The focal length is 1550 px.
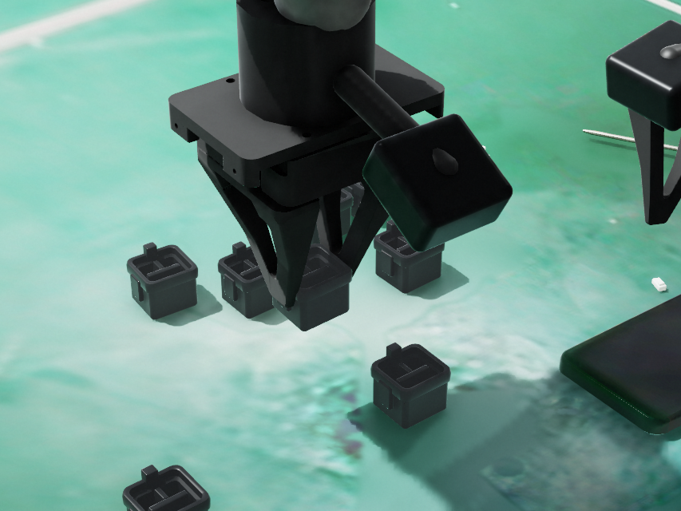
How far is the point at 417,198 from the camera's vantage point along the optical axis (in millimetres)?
571

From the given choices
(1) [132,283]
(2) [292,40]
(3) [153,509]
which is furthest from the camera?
(1) [132,283]

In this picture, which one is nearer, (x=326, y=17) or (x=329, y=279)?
(x=326, y=17)

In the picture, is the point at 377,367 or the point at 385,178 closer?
the point at 385,178

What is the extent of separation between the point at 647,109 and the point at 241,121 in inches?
6.83

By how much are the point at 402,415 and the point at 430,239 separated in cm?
17.0

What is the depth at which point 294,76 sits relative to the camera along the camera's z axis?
0.614 meters

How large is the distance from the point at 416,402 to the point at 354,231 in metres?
0.093

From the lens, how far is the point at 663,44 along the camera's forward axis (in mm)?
665

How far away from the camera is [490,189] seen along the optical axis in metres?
0.582

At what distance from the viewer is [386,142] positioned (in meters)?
0.581

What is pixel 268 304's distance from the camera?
2.644 ft

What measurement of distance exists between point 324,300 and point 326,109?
0.108m

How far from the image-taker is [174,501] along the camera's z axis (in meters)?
0.661

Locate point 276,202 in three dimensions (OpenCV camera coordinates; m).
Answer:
(-0.026, -0.022, 0.634)

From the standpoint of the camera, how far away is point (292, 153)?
0.616 metres

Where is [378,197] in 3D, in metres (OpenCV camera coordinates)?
(0.015, -0.022, 0.590)
